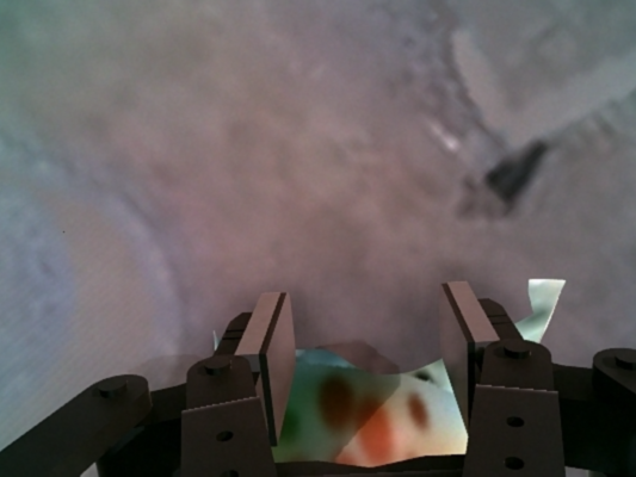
- what is distance between the spot at <544, 445> and the spot at <455, 448>
Use centimetres. Answer in a sentence.
- Going straight from the spot at <544, 445> to the spot at <455, 448> covers 8.0 centimeters.
- For this image, determine the depth of the spot at <162, 402>. Use centimetres. Answer in a sentence.
- The range from the camera to the spot at <162, 402> is 11.4 centimeters.
- Is the spot at <544, 445> further away from the camera than the spot at <455, 448>? Yes or no?
- No
- Identify whichever of the spot at <159, 463> and the spot at <301, 454> lies farther from the camera. Answer in a sentence.
- Of the spot at <159, 463> and the spot at <301, 454>, the one sitting further away is the spot at <301, 454>.
- How far back from the lens is the spot at <470, 427>? Use centimetres. Answer in a sentence.
- Along the camera's viewing axis, the spot at <470, 427> is 8.1 centimeters out.
- Does the gap between the lens and the spot at <238, 370> exceed 5 centimeters? Yes or no?
- Yes
